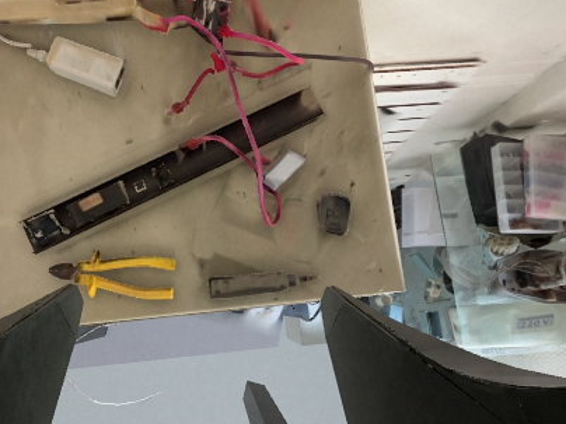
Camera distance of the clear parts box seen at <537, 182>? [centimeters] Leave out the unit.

113.3

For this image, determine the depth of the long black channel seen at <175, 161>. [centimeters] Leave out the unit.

57.3

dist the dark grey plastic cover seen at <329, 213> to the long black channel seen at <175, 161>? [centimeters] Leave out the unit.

21.9

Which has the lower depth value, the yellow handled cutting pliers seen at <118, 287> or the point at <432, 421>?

point at <432, 421>

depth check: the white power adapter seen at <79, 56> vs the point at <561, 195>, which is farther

point at <561, 195>

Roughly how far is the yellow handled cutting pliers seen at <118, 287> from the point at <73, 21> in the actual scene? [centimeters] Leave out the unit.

38.1

